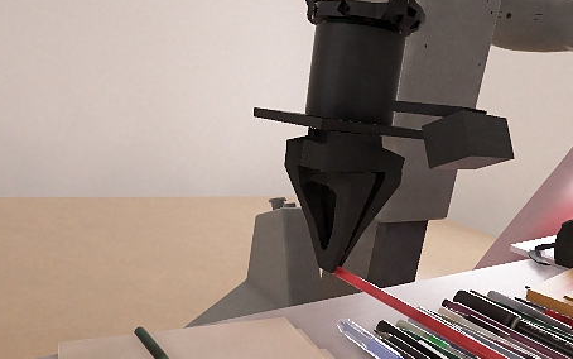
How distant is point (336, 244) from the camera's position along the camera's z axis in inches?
11.76

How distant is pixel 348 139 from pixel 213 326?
137mm

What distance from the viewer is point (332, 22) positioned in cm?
28.0

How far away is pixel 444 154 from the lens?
0.729 feet

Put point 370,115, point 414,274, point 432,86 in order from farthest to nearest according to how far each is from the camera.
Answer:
point 414,274, point 432,86, point 370,115

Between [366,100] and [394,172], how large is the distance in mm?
49

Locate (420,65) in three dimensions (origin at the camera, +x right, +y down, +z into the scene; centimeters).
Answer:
(18.3, -15.5, 63.6)

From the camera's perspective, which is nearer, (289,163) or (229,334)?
(229,334)

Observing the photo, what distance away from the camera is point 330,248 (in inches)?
12.00

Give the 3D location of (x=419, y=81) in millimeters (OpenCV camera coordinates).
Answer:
(184, -134, 642)

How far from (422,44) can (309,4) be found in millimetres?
367

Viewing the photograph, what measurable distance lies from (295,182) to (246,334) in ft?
0.331

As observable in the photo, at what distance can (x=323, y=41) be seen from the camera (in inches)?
11.04

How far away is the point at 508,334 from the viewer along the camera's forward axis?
321mm

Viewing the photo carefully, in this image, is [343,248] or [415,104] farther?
[343,248]

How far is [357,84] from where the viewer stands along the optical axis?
27.2cm

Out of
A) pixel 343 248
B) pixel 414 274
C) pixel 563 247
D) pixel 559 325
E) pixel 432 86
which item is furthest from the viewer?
pixel 414 274

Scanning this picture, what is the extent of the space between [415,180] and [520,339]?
0.387 m

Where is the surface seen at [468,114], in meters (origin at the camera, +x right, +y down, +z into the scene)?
(0.086, -0.031, 0.217)

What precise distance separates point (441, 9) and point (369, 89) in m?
0.432

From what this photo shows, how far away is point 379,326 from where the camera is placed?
1.018ft

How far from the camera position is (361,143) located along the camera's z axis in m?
0.272

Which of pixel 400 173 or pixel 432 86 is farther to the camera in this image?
pixel 432 86
